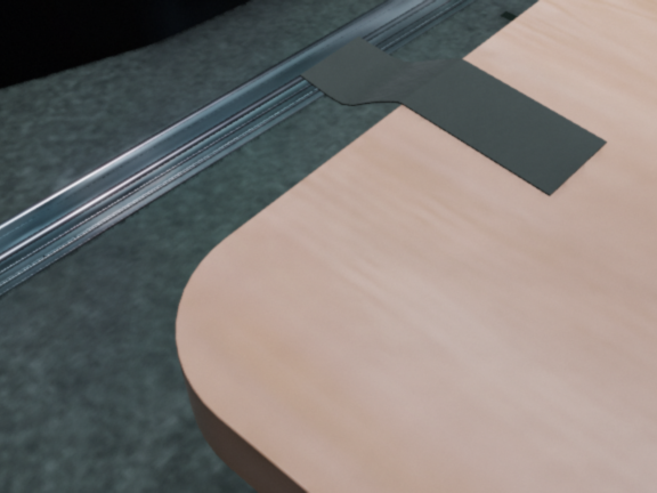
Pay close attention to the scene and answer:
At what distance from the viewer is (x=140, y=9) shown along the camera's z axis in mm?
1256

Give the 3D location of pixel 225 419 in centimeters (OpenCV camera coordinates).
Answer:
(-1.5, 2.6, 13.2)

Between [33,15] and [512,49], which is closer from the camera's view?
[512,49]

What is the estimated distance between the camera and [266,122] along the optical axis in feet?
3.786

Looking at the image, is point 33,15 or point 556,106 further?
point 33,15

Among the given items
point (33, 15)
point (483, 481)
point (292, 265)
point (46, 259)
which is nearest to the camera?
point (483, 481)

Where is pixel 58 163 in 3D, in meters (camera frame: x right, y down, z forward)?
(-0.343, -0.105, 1.136)

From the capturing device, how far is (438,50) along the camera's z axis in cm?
128.2

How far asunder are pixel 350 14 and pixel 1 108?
1.716ft

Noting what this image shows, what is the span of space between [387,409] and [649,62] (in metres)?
0.104

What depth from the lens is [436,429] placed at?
0.129m

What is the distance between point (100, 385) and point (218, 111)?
1.275 ft

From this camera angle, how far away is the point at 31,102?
1221mm

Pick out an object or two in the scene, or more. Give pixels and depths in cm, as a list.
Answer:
- grey tape strip (548, 144): 17.0 cm

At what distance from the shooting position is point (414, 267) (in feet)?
0.493

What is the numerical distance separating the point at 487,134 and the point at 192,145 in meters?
0.933

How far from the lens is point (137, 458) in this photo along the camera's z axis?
2.803ft

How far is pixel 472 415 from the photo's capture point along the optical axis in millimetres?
131
